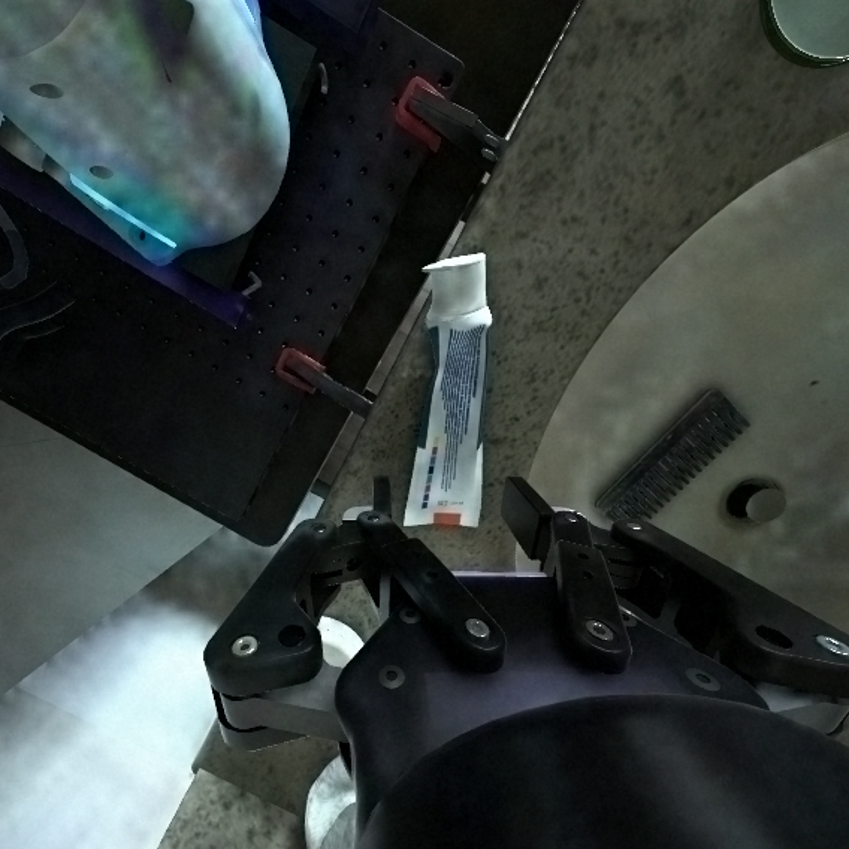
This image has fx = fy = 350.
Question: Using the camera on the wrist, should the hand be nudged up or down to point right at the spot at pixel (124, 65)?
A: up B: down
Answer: A: up

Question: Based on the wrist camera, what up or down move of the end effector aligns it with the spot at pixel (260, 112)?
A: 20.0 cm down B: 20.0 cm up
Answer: B: 20.0 cm up

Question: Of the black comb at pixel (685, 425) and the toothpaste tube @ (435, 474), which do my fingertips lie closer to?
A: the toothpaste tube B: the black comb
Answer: A: the toothpaste tube

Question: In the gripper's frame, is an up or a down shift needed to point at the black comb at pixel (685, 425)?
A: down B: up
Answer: A: down

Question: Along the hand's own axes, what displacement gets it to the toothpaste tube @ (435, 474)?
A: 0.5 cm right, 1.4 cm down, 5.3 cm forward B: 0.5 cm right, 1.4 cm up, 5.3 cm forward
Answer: A: 0.5 cm right, 1.4 cm down, 5.3 cm forward

